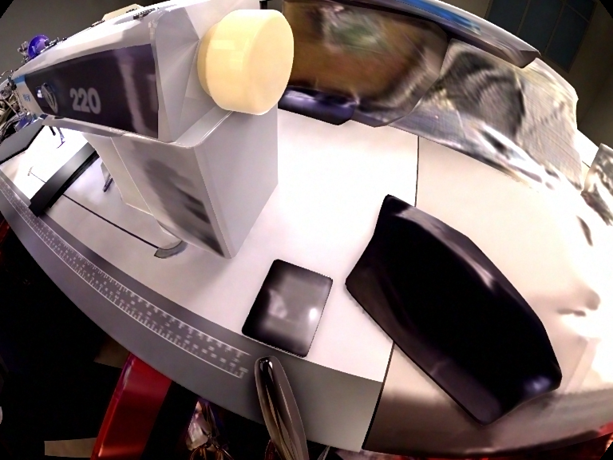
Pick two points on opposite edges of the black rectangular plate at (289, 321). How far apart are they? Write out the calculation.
Real size ~ 6.3 cm
Edge pixels: (257, 296), (320, 318)
Apparent size = sqrt((320 - 257)**2 + (318 - 296)**2) = 67 px
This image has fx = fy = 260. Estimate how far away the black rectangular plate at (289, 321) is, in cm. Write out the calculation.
Distance = focal length * real size / apparent size = 260 * 6.3 / 67 = 24.4 cm
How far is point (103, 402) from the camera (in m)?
0.330
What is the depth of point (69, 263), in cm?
23.3
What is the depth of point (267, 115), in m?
0.220
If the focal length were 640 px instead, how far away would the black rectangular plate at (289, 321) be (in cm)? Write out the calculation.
Distance = focal length * real size / apparent size = 640 * 6.3 / 67 = 60.2 cm
